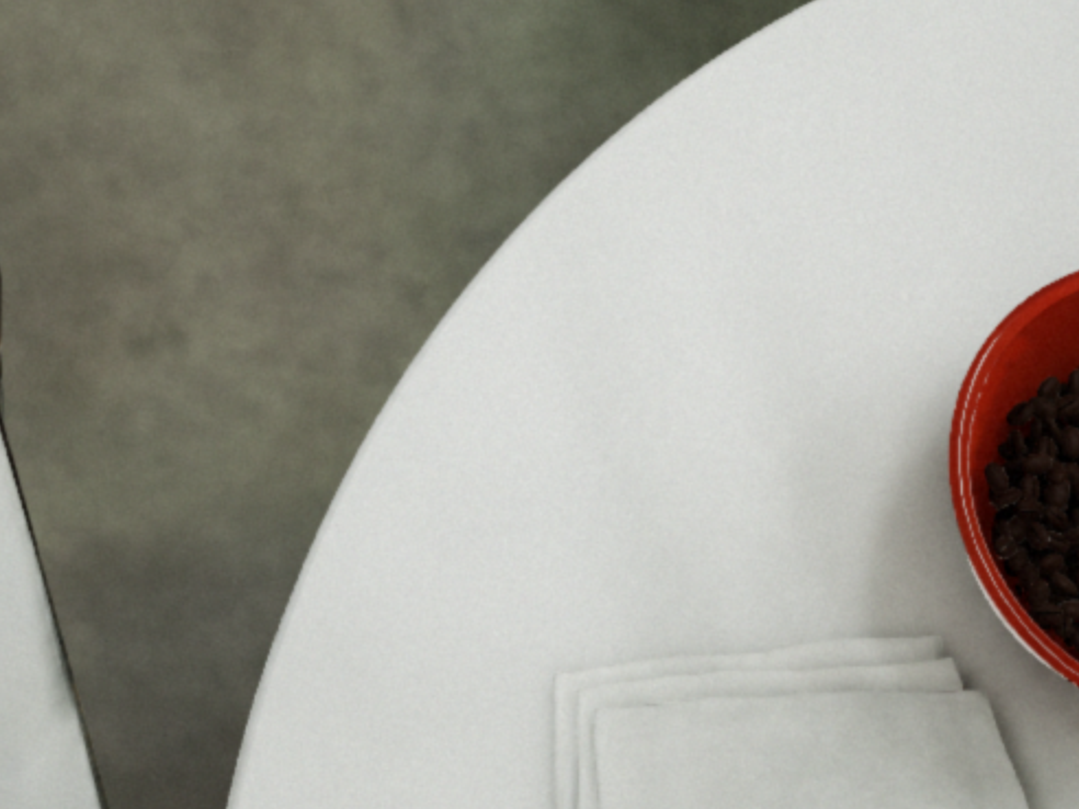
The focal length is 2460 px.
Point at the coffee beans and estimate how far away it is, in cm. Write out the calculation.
Pixel: (1045, 525)
Endpoints: (1036, 453), (1045, 547)
Apparent span = sqrt((1045 - 1036)^2 + (547 - 453)^2) = 94 px
True span: about 3.2 cm
Depth = focal length * true span / apparent span = 2460 * 3.2 / 94 = 83.7 cm
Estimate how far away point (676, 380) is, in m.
0.850
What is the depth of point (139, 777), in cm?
154.9
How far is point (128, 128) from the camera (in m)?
1.681
